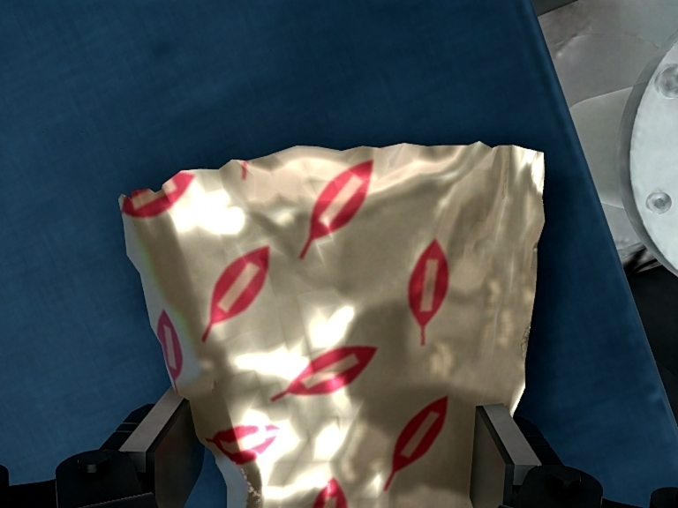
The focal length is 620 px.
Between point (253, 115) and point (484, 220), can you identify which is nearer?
point (484, 220)

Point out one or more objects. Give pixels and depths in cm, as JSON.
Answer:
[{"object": "gold packet", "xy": [357, 395], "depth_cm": 12.2}]

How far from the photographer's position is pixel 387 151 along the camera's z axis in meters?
0.13

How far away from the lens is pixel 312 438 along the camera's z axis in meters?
0.12

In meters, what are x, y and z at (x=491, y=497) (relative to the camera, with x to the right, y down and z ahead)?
(0.030, 0.048, 0.120)

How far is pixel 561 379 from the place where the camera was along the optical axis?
6.04 inches

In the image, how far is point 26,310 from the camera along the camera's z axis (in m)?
0.17

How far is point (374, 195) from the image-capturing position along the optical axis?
0.12 m

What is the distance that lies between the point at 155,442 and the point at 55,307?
0.07 metres

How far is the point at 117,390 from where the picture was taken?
167 mm

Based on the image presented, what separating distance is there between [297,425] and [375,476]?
2.1cm

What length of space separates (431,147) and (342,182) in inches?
0.79

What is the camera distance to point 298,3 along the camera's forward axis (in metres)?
0.14

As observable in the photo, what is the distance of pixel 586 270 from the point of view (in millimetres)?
148

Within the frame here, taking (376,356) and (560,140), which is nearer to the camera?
(376,356)

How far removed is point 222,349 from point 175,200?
0.03m

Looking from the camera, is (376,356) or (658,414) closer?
(376,356)

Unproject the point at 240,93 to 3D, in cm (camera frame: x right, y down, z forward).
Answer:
(-2.4, -3.9, 15.0)
